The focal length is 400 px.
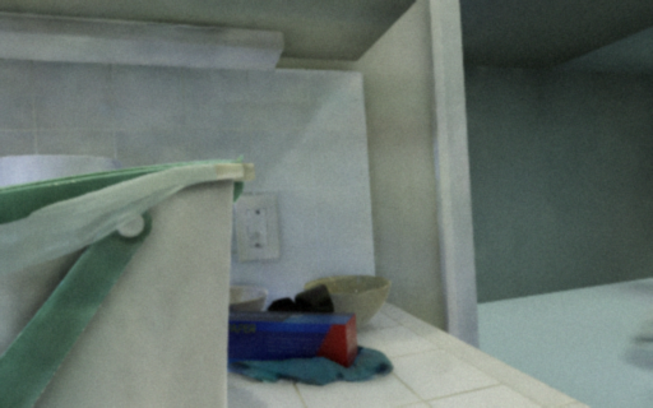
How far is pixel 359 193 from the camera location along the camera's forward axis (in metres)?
0.78

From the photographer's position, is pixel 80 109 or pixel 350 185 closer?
pixel 80 109

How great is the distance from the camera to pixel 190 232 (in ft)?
0.86

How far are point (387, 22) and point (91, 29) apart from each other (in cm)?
42.6

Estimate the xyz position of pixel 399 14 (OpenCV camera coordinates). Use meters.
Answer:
(0.109, -0.283, 0.592)

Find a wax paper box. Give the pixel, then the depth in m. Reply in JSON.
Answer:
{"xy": [296, 337], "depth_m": 0.478}

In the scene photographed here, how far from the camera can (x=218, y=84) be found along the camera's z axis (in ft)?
2.31

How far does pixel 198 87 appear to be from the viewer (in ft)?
2.27

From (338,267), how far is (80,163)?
1.494ft

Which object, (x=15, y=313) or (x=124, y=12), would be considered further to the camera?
(x=124, y=12)

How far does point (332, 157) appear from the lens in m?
0.76

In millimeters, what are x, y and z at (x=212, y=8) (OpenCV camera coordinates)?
(-156, -268, 543)

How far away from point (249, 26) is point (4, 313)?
522 mm

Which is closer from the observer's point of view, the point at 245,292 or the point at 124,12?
the point at 124,12

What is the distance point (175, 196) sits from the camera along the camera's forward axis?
0.824ft

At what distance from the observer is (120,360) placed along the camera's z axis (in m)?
0.23

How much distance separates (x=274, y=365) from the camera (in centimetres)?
46.8

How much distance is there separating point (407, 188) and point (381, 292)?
27.3 centimetres

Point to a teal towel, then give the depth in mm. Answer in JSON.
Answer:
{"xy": [274, 370], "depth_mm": 461}
